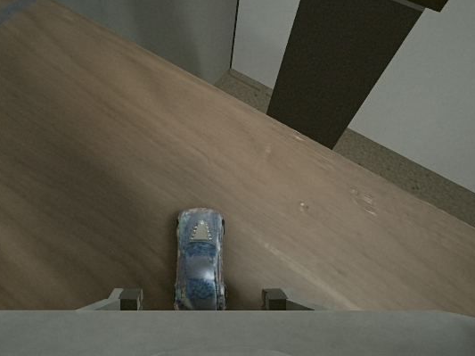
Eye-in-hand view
Input: Where's the toy car at 207,234 relative to you, gripper frame, all three ways?
Output: 0.5 centimetres right, 2.8 centimetres up, 4.2 centimetres forward
Input: how far till the fingertips are even with the surface at 368,304
Output: Approx. 3.4 centimetres
Input: find the forward offset of the surface at 34,173 from the fingertips along the approach axis
Output: Approx. 8.3 centimetres
Input: the move, not forward, that aims the claw at the surface at 34,173?
Output: 13.0 centimetres left, 6.8 centimetres up
Input: Must the end effector translate rightward to align with the surface at 368,304?
Output: Yes
